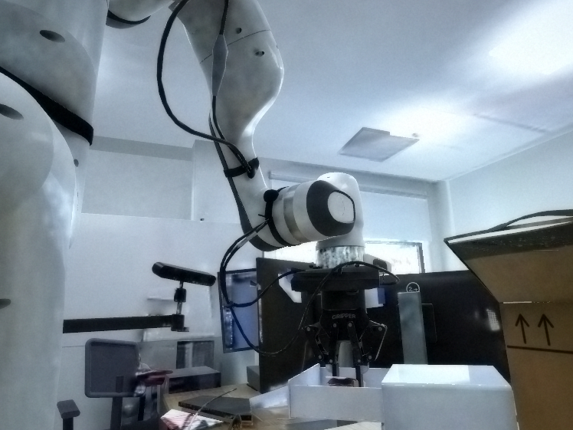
**Question:** Say which is more distant from the camera: pixel (221, 36) or pixel (323, 307).
**Answer:** The farther one is pixel (323, 307).

**Question:** Pixel (160, 371) and pixel (283, 425): which one is nearer to the camera?
**Answer:** Pixel (283, 425), it seems.

**Question:** What's the z-distance of pixel (446, 331) from the camera? Roughly is fine.
**Answer:** Estimated at 117 cm.

**Question:** What distance is pixel (365, 337) from the camera at? Roughly is fine.
**Answer:** Approximately 132 cm.

**Question:** How far back from the lens is pixel (401, 390)? Roughly is fine.
**Answer:** Somewhere near 49 cm.

**Question:** Any idea how far pixel (323, 307) is from pixel (283, 425)? Roughly is fine.
**Answer:** My estimate is 69 cm.

